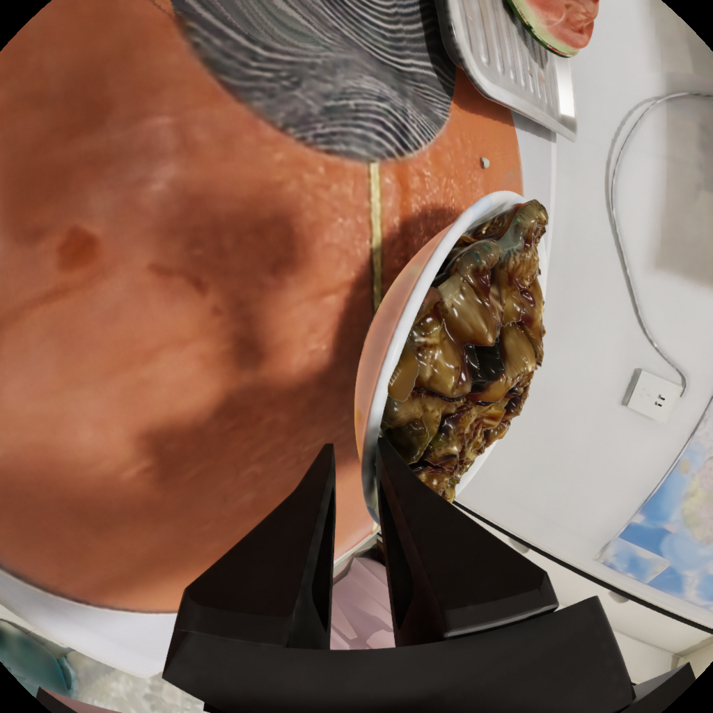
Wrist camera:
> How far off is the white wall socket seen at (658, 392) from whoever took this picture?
Roughly 0.413 m from the viewpoint.
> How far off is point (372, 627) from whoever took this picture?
Roughly 1.177 m from the viewpoint.
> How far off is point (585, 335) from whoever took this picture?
Roughly 0.515 m from the viewpoint.
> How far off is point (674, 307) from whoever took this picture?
Roughly 0.357 m from the viewpoint.
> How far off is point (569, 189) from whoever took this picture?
Roughly 0.429 m from the viewpoint.
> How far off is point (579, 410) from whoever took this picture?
Roughly 0.574 m from the viewpoint.
